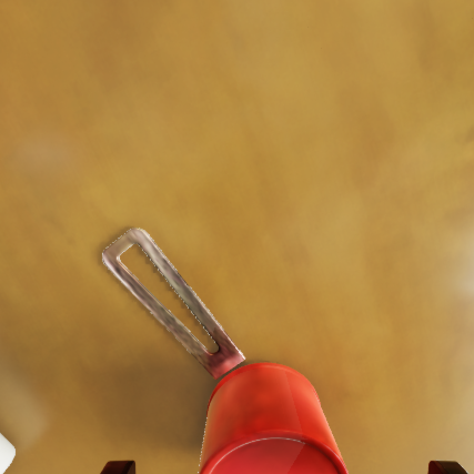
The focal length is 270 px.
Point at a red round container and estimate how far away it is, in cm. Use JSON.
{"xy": [265, 413], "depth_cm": 8.7}
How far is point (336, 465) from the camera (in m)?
0.08
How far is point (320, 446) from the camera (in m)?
0.08
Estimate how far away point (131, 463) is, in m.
0.07
